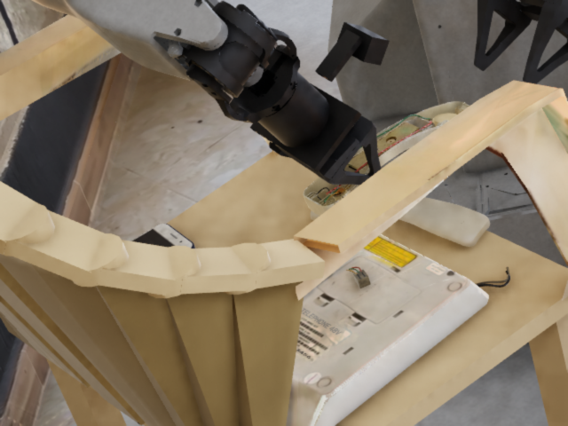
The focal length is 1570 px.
From the viewpoint of this photo, the cream handset cover at [457, 230] is 1.55 m away.
Relative to the camera, the small grey connector at [363, 282] sits at a depth of 1.48 m.
The spot at pixel [69, 165] appears at a camera distance of 2.58 m.
The spot at pixel [428, 99] sits 2.09 m from the camera.
Along the camera's viewing axis, the spot at pixel [528, 340] is 1.44 m out.
Comparing the spot at pixel [512, 392] and the spot at pixel [350, 55], the smaller distance from the camera belongs to the spot at pixel [350, 55].
From the lens, the spot at pixel [406, 43] is about 2.05 m away.
Along the camera's viewing axis, the spot at pixel [377, 81] is 2.08 m out.
